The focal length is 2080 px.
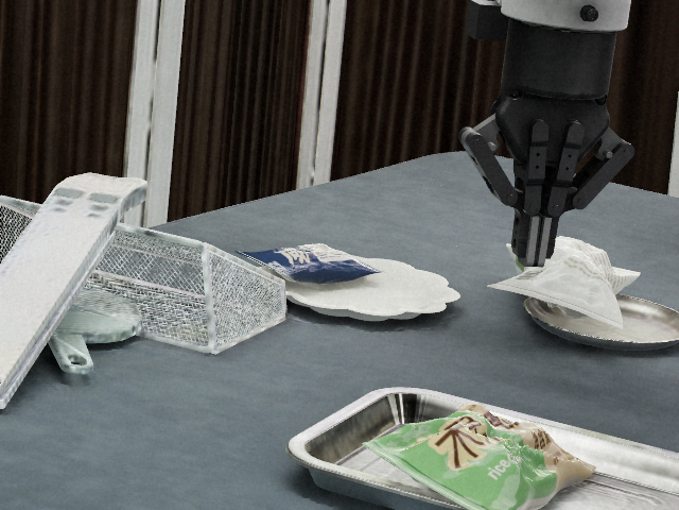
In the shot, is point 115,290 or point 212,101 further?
point 212,101

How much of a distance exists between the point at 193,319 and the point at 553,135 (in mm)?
305

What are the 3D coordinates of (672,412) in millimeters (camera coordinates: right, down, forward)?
(233, 111, 1462)

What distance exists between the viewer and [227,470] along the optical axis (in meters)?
1.264

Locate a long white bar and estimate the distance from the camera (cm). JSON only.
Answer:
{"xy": [88, 215], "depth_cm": 147.5}

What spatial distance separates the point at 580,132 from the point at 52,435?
16.85 inches

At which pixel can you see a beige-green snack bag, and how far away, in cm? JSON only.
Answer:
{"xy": [485, 470], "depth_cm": 119.4}

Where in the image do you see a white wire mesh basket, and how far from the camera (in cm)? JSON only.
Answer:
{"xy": [166, 244], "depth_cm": 152.6}

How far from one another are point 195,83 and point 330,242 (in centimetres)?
25.7

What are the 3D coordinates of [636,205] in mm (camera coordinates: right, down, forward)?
(297, -49, 2086)

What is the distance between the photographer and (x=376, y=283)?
169.7 centimetres

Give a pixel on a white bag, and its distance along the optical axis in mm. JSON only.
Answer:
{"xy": [570, 271], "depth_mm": 1572}

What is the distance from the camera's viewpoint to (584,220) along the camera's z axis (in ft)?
6.558

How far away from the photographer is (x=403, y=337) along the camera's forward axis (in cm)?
156.8

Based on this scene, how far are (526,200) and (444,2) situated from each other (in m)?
1.029

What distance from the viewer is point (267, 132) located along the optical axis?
222.7 cm

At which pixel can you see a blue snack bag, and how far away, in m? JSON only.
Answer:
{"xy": [326, 262], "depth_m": 1.655}

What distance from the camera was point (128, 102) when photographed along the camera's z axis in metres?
1.883

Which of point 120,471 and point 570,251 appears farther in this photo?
point 570,251

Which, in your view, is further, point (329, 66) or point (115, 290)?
point (329, 66)

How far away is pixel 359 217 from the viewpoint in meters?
1.915

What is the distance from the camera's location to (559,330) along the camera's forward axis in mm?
1593
